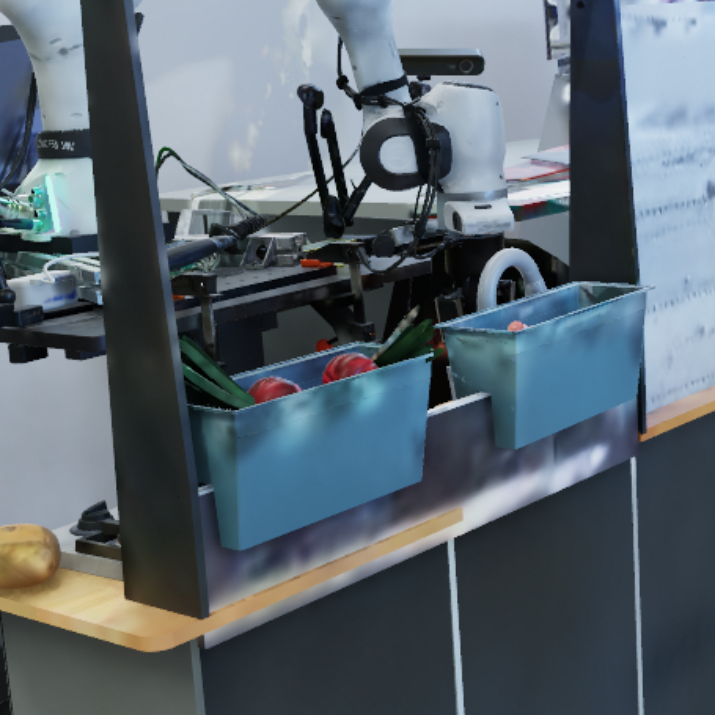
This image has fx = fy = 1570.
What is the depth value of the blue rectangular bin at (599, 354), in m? 1.61 metres.
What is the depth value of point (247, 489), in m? 1.25 metres.
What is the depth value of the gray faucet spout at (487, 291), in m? 1.63 metres.
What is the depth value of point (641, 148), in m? 1.77 metres.
